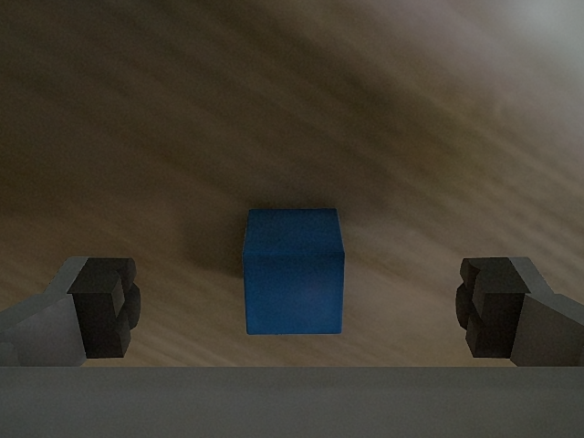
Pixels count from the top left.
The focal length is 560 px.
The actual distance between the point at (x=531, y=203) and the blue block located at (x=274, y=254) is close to 7.8 cm.
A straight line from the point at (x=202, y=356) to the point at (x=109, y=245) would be 4.9 cm long.
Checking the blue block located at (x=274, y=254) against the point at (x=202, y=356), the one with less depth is the blue block located at (x=274, y=254).
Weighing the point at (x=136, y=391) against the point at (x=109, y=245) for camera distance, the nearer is the point at (x=136, y=391).
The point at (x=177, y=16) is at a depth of 13.8 cm.
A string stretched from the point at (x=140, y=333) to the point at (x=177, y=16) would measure 10.0 cm.
